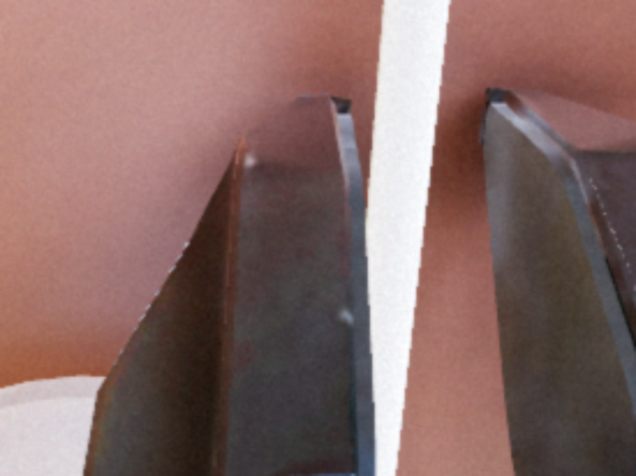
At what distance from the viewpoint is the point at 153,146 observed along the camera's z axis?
0.370 ft

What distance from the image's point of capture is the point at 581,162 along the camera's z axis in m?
0.08

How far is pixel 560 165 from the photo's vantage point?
3.19 inches

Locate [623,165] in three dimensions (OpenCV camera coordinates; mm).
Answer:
(20, -5, 78)

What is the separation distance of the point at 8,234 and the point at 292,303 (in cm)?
5.8

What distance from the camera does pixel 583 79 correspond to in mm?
108

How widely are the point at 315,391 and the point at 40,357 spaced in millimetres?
72

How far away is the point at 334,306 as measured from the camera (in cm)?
6.9

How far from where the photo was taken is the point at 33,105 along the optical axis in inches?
4.34

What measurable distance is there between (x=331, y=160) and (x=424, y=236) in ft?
0.12

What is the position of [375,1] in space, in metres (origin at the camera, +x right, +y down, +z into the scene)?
(0.005, -0.021, 0.104)

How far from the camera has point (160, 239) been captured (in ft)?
0.39

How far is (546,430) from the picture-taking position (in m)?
0.08

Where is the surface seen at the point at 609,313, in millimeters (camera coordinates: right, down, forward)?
(16, 4, 68)

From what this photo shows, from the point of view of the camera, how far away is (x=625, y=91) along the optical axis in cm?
10.9

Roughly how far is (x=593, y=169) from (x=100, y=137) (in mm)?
52

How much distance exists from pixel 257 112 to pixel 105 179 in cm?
1.7
